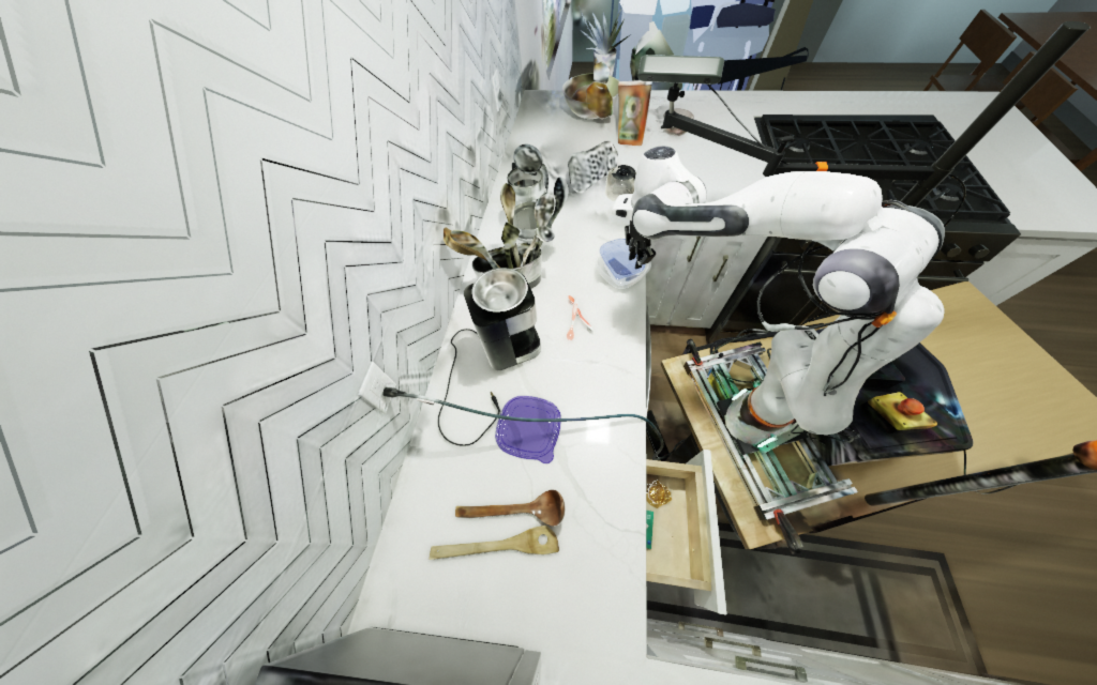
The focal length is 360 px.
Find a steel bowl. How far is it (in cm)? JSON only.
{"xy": [502, 294], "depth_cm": 91.1}
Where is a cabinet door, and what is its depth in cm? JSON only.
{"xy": [717, 253], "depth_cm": 154.8}
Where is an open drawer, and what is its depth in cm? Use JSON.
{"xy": [694, 567], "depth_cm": 93.9}
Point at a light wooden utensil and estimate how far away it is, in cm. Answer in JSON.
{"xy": [528, 541], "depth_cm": 84.6}
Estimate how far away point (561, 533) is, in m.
0.86
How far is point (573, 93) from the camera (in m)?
1.78
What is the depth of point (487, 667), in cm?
59.6
